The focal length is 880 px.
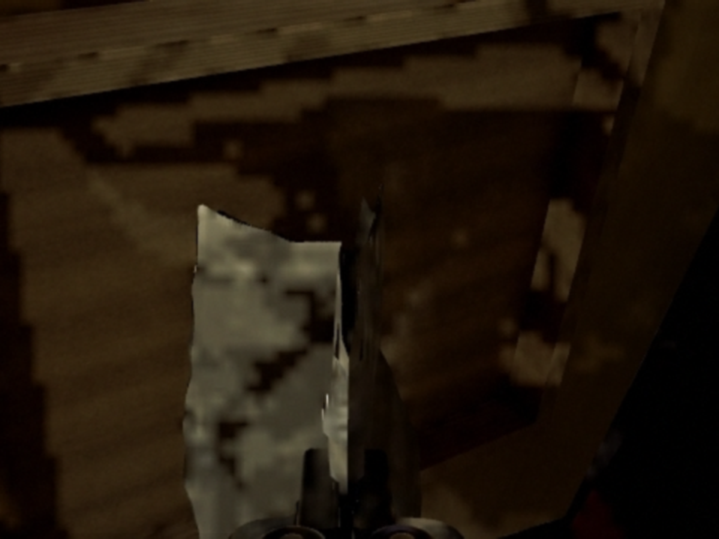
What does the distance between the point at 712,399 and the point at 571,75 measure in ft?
2.786

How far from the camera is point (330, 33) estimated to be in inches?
7.45

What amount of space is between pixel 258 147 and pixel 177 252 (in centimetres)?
3.3

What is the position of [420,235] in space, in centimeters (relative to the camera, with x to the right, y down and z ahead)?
(1.8, -1.0, 26.4)

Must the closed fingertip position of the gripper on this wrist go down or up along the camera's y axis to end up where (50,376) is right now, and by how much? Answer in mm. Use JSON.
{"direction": "up", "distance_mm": 20}

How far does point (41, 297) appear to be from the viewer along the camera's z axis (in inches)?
8.08

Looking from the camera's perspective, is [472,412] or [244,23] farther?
[472,412]

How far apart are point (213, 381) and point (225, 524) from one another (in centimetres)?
5.2

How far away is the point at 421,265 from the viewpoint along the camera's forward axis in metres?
0.271

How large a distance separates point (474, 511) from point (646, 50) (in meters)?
0.221

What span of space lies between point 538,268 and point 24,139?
17.9cm

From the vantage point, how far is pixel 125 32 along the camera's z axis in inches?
6.83

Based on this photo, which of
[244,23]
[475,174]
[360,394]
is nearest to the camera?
[360,394]

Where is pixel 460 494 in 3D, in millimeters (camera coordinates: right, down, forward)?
(43, 96, 375)

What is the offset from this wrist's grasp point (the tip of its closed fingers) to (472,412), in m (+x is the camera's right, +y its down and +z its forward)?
(0.045, 0.006, 0.142)

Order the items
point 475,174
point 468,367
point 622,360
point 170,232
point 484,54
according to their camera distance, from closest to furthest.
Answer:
point 170,232 → point 484,54 → point 475,174 → point 468,367 → point 622,360

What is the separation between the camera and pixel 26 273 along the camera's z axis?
0.656 ft

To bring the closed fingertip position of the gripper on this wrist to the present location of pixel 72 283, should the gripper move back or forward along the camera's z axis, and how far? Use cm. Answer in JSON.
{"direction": "forward", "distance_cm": 2.3}

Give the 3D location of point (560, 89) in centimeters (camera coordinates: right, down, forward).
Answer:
(6.0, -5.4, 26.3)

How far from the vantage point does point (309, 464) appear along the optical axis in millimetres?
173

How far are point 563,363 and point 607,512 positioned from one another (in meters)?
0.924

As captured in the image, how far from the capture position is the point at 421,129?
242mm

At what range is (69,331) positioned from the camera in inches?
8.45

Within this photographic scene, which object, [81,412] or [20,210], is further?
[81,412]

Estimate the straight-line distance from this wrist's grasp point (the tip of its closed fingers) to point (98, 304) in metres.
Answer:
0.078

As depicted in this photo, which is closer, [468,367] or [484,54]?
[484,54]

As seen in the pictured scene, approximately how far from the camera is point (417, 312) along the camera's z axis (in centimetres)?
28.2
